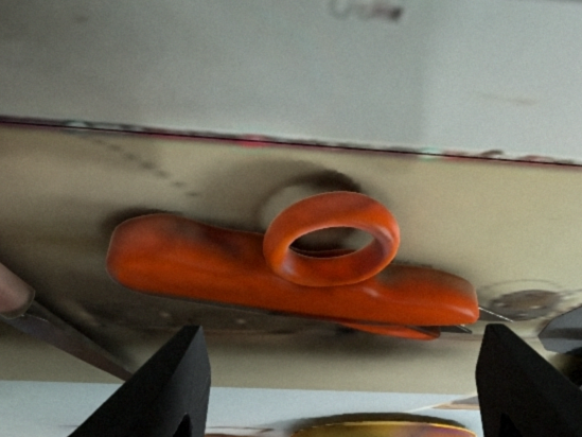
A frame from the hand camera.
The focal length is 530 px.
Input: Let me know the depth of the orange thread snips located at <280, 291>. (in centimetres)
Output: 14.0
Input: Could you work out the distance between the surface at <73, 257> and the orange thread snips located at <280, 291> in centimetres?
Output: 6.1
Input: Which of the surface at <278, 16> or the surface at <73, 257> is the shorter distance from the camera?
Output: surface at <278, 16>
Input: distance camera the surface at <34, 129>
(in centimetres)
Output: 11.2
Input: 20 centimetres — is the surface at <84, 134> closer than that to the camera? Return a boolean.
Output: True
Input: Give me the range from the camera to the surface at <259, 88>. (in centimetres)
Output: 10.1
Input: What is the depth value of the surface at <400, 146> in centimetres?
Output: 11.2
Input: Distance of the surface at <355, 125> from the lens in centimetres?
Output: 10.8
